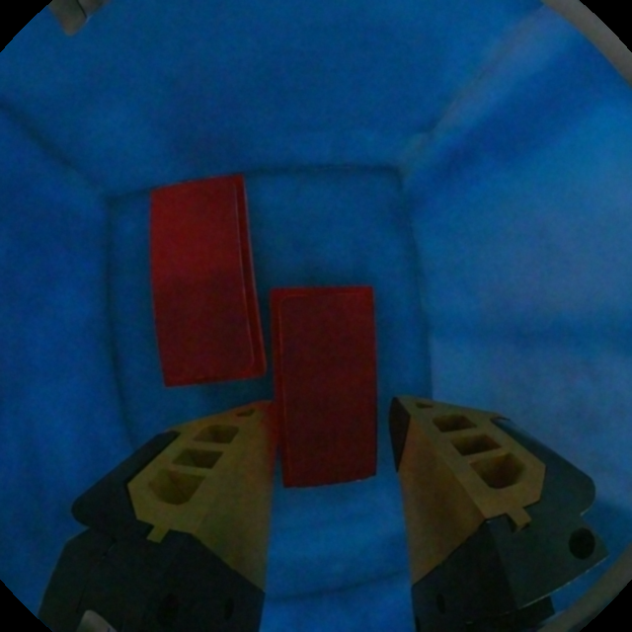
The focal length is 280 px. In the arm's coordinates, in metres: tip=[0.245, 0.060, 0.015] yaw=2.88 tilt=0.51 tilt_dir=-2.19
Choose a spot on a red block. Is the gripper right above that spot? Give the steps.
Red block: pixel (195, 216)
Where the gripper would land: (329, 407)
Error right in the image ~ -0.042 m
Error up in the image ~ 0.062 m
Image right, in the arm's axes = (cos(yaw), sin(yaw)) = (cos(2.88), sin(2.88)) = (-0.966, 0.259)
Image up, in the arm's axes = (-sin(yaw), cos(yaw)) = (-0.259, -0.966)
Move = error right * image right + error up * image up = -0.042 * (-0.966, 0.259) + 0.062 * (-0.259, -0.966) = (0.025, -0.071) m
Target = tip + move = (0.245, 0.060) + (0.025, -0.071) = (0.270, -0.011) m
Length of the move = sqrt(0.025**2 + (-0.071)**2) = 0.075 m
Lined up (within 0.02 m)? 0.075 >= 0.02, so no
